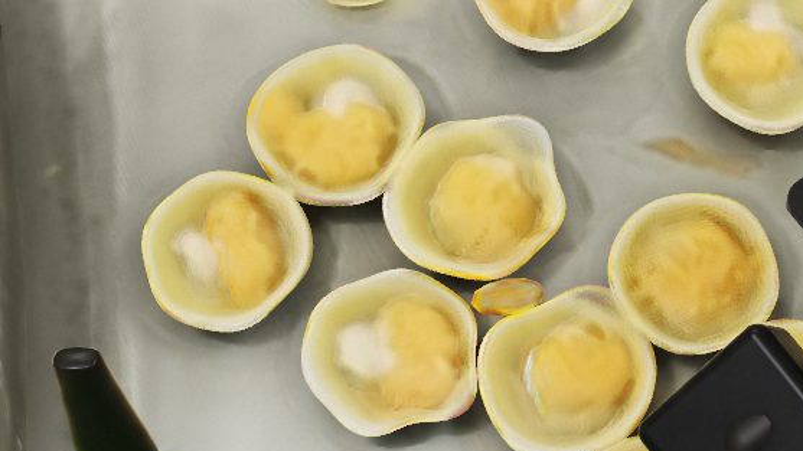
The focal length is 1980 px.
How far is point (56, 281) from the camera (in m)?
0.629
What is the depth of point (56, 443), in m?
0.613
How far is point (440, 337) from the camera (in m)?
0.598
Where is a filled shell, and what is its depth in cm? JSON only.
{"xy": [400, 360], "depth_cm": 59.8}
